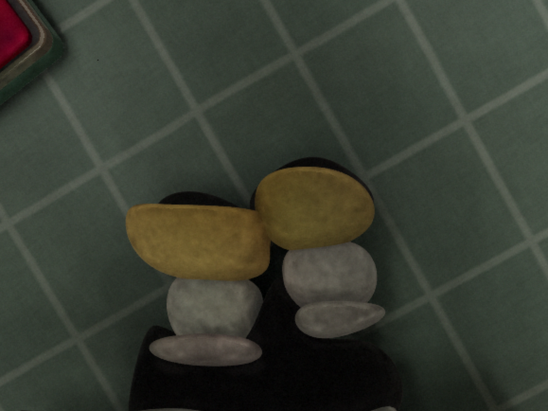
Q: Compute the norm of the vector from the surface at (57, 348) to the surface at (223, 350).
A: ~8.1 cm
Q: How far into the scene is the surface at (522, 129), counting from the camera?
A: ~21.2 cm
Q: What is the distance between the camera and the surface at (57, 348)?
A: ~22.1 cm
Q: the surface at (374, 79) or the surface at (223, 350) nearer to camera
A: the surface at (223, 350)
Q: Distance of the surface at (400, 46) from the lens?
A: ~21.1 cm
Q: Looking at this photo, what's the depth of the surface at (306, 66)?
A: ~21.2 cm
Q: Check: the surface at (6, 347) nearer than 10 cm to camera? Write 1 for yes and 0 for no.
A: 0
